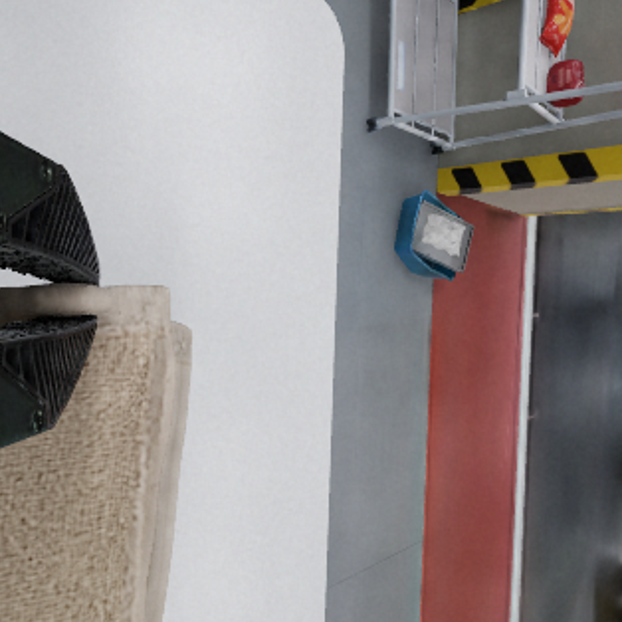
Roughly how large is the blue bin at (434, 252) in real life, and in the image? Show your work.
Real size: about 26.8 cm
Opposite edges: (424, 277), (441, 201)
Size in pixels = sqrt((441 - 424)^2 + (277 - 201)^2) = 78 px
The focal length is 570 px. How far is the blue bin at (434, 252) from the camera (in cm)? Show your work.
Depth = focal length * real size / size in pixels = 570 * 26.8 / 78 = 195.8 cm
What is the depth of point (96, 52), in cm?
32.0
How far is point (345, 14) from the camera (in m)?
1.67
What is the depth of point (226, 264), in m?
0.39
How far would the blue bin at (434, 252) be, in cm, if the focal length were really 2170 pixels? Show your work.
Depth = focal length * real size / size in pixels = 2170 * 26.8 / 78 = 745.6 cm
